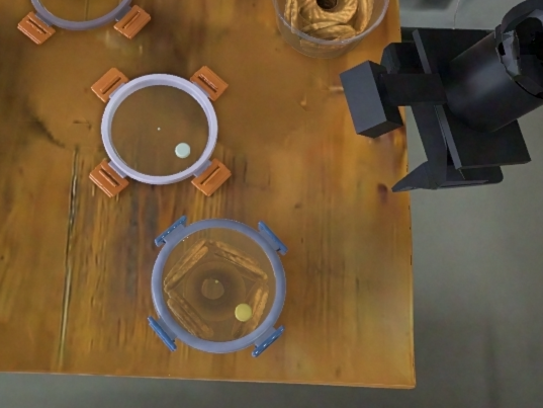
Report the depth value at the clear lid at (230, 296). Report lengths in mm. Reply in plain English. -> The depth of the clear lid at (230, 296) is 703 millimeters.
Report the depth value at point (133, 7). Report lengths in mm. Reply in plain English. -> The depth of point (133, 7) is 844 millimeters.
Report the depth value at point (462, 152). Report lengths in mm. Reply in plain English. -> The depth of point (462, 152) is 542 millimeters.
